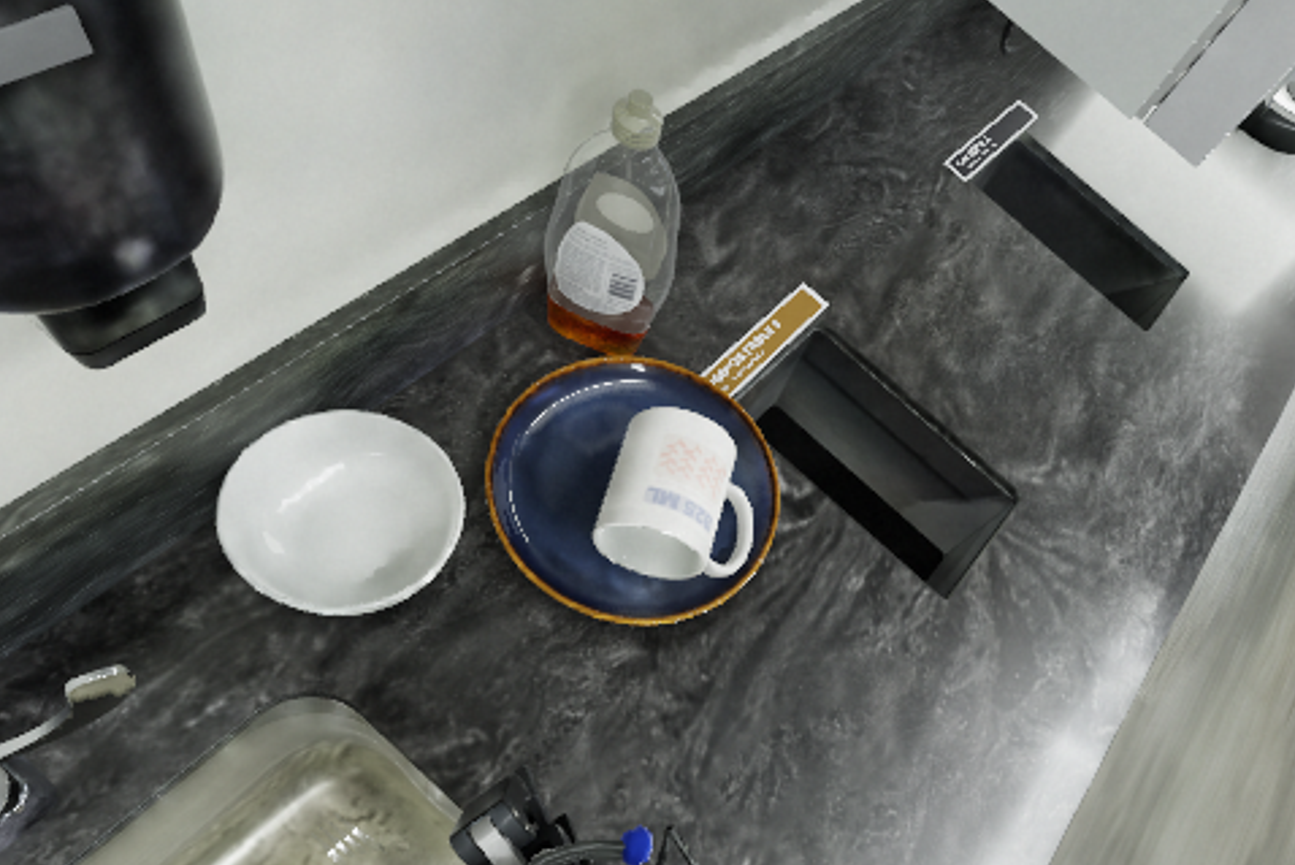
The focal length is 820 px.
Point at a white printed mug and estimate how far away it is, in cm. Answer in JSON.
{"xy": [643, 516], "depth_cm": 53.7}
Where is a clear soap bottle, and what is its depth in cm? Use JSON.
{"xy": [627, 234], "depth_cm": 56.4}
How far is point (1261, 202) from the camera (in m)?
1.089
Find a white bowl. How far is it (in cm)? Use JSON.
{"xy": [372, 513], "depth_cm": 56.8}
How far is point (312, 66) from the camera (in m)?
0.383
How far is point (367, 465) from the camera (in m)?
0.571
